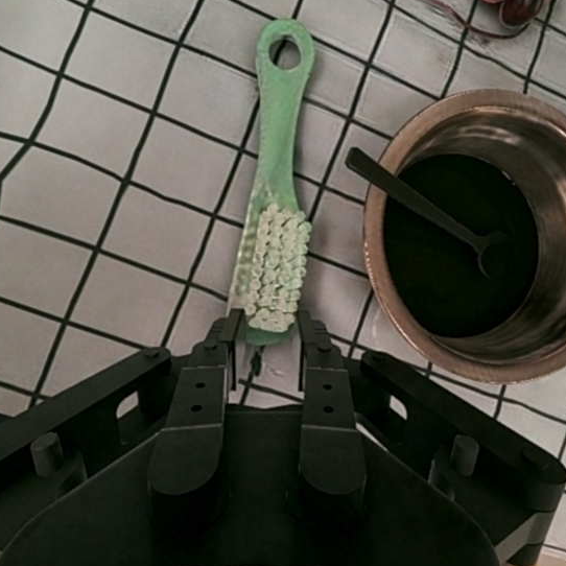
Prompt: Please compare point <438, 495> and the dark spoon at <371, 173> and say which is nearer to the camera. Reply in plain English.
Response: It looks like point <438, 495> is nearer.

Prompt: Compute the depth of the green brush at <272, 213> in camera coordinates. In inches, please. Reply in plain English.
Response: I'd estimate 5.9 inches.

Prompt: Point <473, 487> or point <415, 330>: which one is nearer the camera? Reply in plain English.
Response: Point <473, 487> is the nearer one.

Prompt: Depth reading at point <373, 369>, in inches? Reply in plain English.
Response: Approximately 4.0 inches.

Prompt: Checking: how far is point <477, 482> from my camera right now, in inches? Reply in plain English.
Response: About 2.8 inches from the camera.

